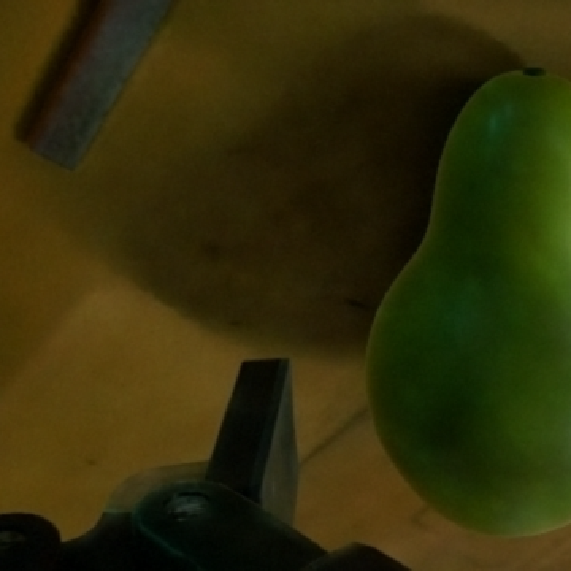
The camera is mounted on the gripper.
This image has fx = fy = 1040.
<question>Point the gripper at the small flat strip: going by the camera picture, up or down?</question>
<answer>In image space, the end effector points at the small flat strip after moving up.</answer>
<question>Distance from the end of the fingers to the green avocado, please. [cm]</question>
<answer>The green avocado sits 2.1 cm from the gripper's fingertips.</answer>
<question>Measured only along the gripper's pointing direction, how far away from the fingertips is the small flat strip, in cm?</question>
<answer>The fingertips would draw level with the small flat strip after a forward move of 5.3 cm.</answer>
<question>Give me the range from the camera to the spot at pixel <100, 195>. [cm]</question>
<answer>The spot at pixel <100, 195> lies at roughly 22.8 cm from the camera.</answer>
<question>Which way and how far, horizontally and vertically, to line the fingers up with the spot at pixel <100, 195>, in cm?</question>
<answer>To face the spot at pixel <100, 195> head-on, the hand should translate 8.9 cm left and 1.0 cm up.</answer>
